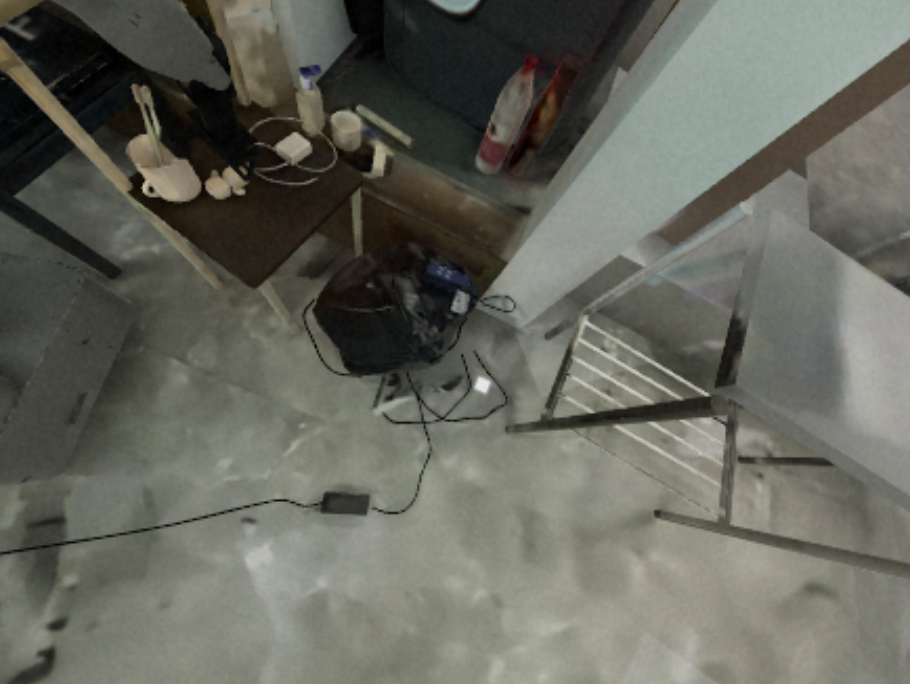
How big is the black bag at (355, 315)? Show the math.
Physical size ~ 25.8 cm
Edge pixels: (335, 285), (387, 362)
Apparent size = sqrt((387 - 335)**2 + (362 - 285)**2) = 93 px
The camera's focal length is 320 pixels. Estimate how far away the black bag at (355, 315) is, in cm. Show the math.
Distance = focal length * physical size / apparent size = 320 * 25.8 / 93 = 88.8 cm
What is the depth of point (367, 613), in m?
0.90
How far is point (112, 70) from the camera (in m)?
0.80
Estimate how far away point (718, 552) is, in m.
1.20
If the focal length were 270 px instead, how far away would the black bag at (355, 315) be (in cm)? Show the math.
Distance = focal length * physical size / apparent size = 270 * 25.8 / 93 = 74.9 cm
